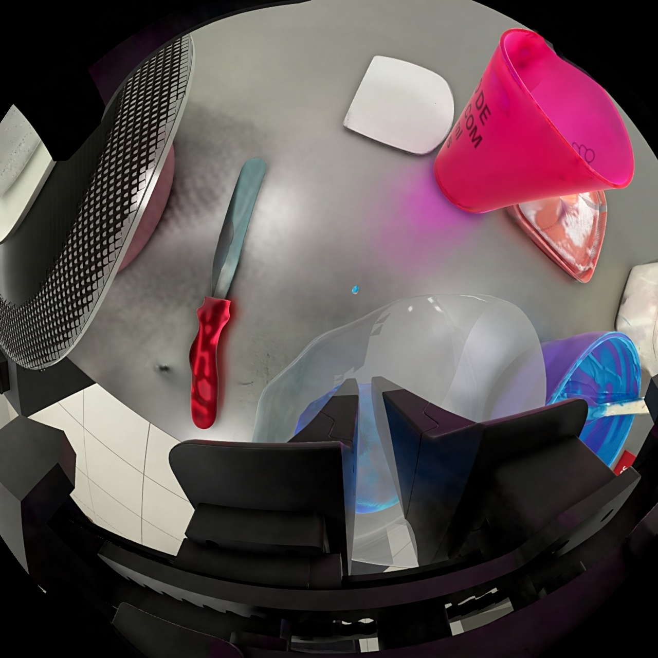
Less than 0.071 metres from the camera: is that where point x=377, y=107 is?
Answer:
no
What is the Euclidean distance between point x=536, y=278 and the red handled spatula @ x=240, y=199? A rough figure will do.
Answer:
0.25 metres
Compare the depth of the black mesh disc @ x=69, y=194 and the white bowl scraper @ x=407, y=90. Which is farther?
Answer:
the white bowl scraper
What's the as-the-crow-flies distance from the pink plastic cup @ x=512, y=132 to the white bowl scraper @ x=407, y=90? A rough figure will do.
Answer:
0.15 metres
